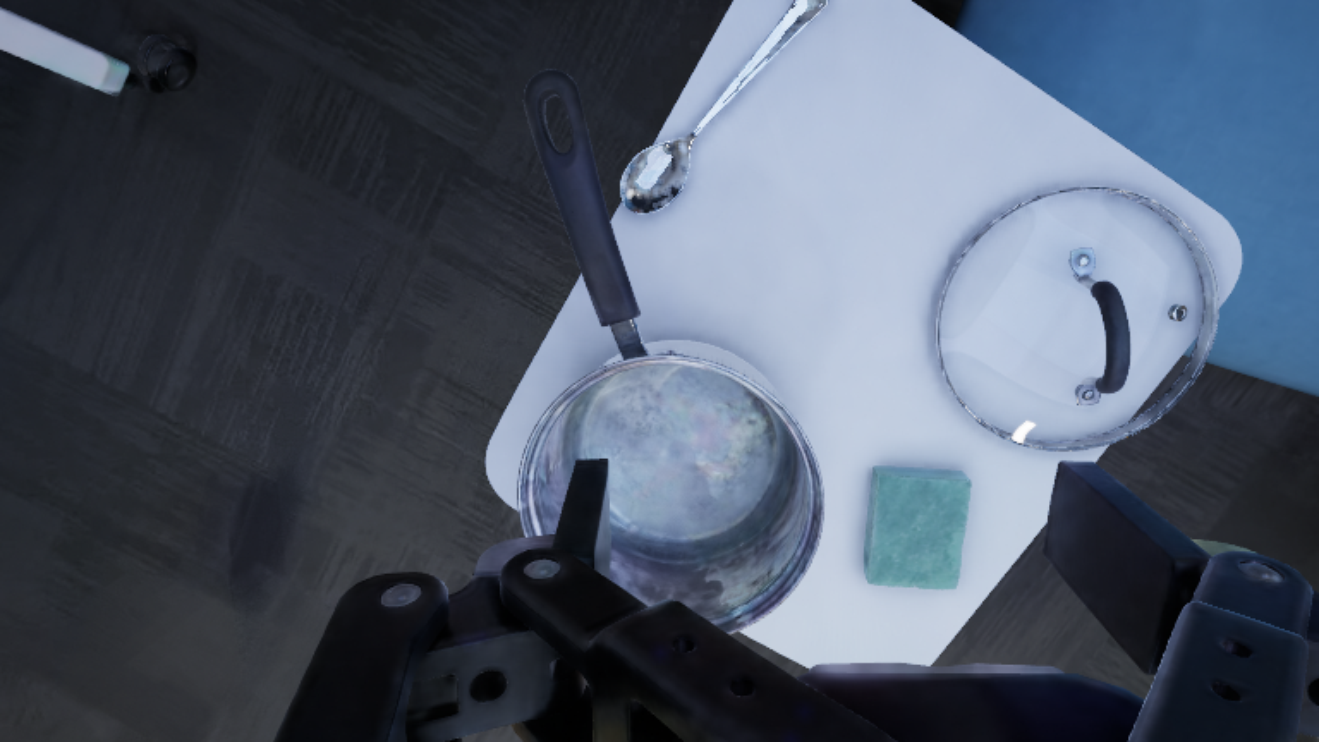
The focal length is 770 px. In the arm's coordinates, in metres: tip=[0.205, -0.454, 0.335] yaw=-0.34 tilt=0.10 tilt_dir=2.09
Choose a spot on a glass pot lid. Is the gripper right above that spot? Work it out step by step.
Glass pot lid: pixel (1082, 285)
Spot straight below the gripper: (760, 279)
Error right in the image ≈ 0.190 m
Error up in the image ≈ 0.000 m
Image right, in the arm's axes = (cos(yaw), sin(yaw)) = (cos(-0.34), sin(-0.34)) = (0.943, -0.333)
Image up, in the arm's axes = (-sin(yaw), cos(yaw)) = (0.333, 0.943)
Move = error right * image right + error up * image up = 0.190 * (0.943, -0.333) + 0.000 * (0.333, 0.943) = (0.179, -0.063) m
New position = tip + move = (0.205, -0.454) + (0.179, -0.063) = (0.384, -0.517) m
Distance to move = sqrt(0.179^2 + (-0.063)^2) = 0.190 m
Lined up (within 0.02 m)? 0.190 >= 0.02, so no
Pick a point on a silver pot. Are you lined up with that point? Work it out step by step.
Silver pot: pixel (708, 545)
Spot straight below the gripper: (760, 279)
Error right in the image ≈ -0.032 m
Error up in the image ≈ -0.186 m
Image right, in the arm's axes = (cos(yaw), sin(yaw)) = (cos(-0.34), sin(-0.34)) = (0.943, -0.333)
Image up, in the arm's axes = (-sin(yaw), cos(yaw)) = (0.333, 0.943)
Move = error right * image right + error up * image up = -0.032 * (0.943, -0.333) + (-0.186) * (0.333, 0.943) = (-0.092, -0.165) m
New position = tip + move = (0.205, -0.454) + (-0.092, -0.165) = (0.113, -0.619) m
Distance to move = sqrt((-0.092)^2 + (-0.165)^2) = 0.189 m
Lined up (within 0.02 m)? 0.189 >= 0.02, so no
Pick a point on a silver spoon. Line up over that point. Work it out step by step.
Silver spoon: pixel (662, 179)
Spot straight below the gripper: (760, 279)
Error right in the image ≈ -0.065 m
Error up in the image ≈ 0.063 m
Image right, in the arm's axes = (cos(yaw), sin(yaw)) = (cos(-0.34), sin(-0.34)) = (0.943, -0.333)
Image up, in the arm's axes = (-sin(yaw), cos(yaw)) = (0.333, 0.943)
Move = error right * image right + error up * image up = -0.065 * (0.943, -0.333) + 0.063 * (0.333, 0.943) = (-0.040, 0.081) m
New position = tip + move = (0.205, -0.454) + (-0.040, 0.081) = (0.165, -0.373) m
Distance to move = sqrt((-0.040)^2 + 0.081^2) = 0.090 m
Lined up already (within 0.02 m)? 0.090 >= 0.02, so no
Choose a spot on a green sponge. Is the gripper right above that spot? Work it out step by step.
Green sponge: pixel (923, 557)
Spot straight below the gripper: (760, 279)
Error right in the image ≈ 0.113 m
Error up in the image ≈ -0.185 m
Image right, in the arm's axes = (cos(yaw), sin(yaw)) = (cos(-0.34), sin(-0.34)) = (0.943, -0.333)
Image up, in the arm's axes = (-sin(yaw), cos(yaw)) = (0.333, 0.943)
Move = error right * image right + error up * image up = 0.113 * (0.943, -0.333) + (-0.185) * (0.333, 0.943) = (0.045, -0.212) m
New position = tip + move = (0.205, -0.454) + (0.045, -0.212) = (0.250, -0.666) m
Distance to move = sqrt(0.045^2 + (-0.212)^2) = 0.217 m
Lined up (within 0.02 m)? 0.217 >= 0.02, so no
